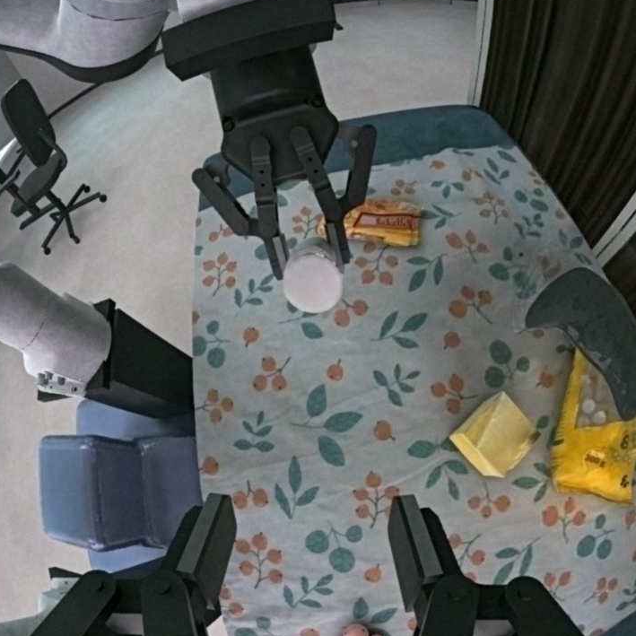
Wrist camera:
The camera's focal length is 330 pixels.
Input: How far would the fingers have to move in a straight line to touch the yellow box at (499, 444)?
Output: About 28.1 cm.
Input: Forward distance along the gripper's axis, fingertips to the yellow plastic bag at (594, 437)?
Output: About 16.8 cm.
Input: How long is a straight line from the fingertips to the spot at (506, 304)?
Output: About 43.4 cm.
